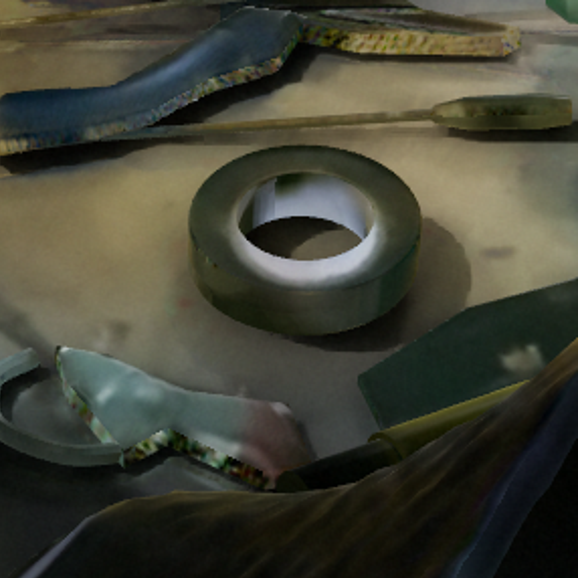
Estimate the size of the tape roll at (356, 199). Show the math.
Physical size ≈ 6.7 cm
Opposite edges: (188, 240), (419, 240)
Size in the image = 419 - 188 = 231 px
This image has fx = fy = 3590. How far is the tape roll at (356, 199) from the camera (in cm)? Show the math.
Depth = focal length · physical size / size in the image = 3590 · 6.7 / 231 = 104.1 cm
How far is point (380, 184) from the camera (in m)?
1.059
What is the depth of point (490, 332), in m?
1.034
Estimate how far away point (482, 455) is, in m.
0.745
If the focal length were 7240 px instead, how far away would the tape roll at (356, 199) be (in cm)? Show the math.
Depth = focal length · physical size / size in the image = 7240 · 6.7 / 231 = 210.0 cm
